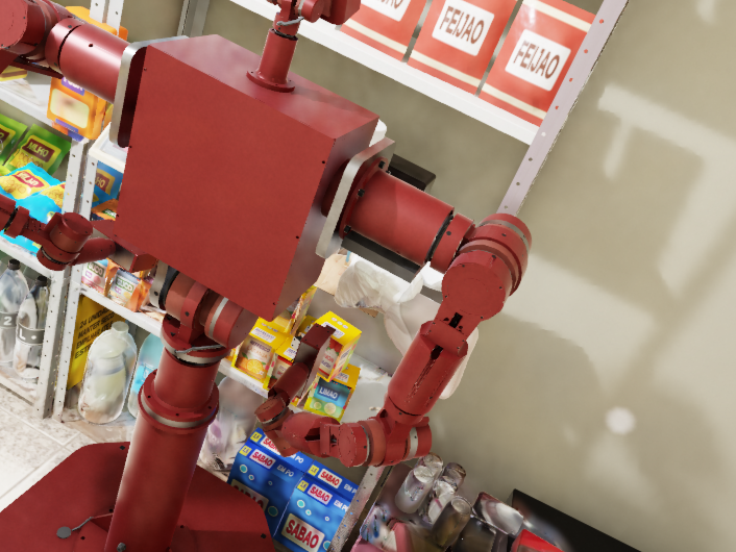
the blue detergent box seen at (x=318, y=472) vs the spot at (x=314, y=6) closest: spot at (x=314, y=6)
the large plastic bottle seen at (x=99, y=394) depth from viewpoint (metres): 1.93
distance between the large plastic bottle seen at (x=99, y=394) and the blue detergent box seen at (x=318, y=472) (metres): 0.65
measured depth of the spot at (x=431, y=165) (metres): 1.62
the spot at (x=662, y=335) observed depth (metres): 1.57
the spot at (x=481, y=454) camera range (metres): 1.88
